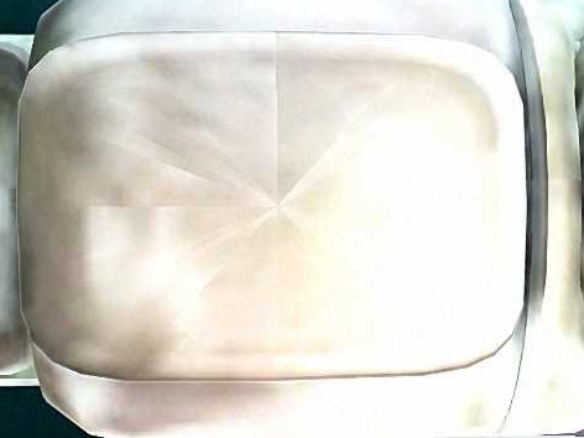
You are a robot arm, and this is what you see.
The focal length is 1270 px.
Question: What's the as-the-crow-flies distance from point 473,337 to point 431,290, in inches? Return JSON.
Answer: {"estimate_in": 0.4}

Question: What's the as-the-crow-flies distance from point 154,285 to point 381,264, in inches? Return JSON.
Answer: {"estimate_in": 1.3}

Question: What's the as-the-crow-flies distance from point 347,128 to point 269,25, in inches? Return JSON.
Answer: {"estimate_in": 1.2}

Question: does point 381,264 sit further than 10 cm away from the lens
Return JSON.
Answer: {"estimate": true}

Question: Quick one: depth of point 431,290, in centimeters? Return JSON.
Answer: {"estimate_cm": 18.4}

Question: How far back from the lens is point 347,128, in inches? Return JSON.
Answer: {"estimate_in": 7.2}

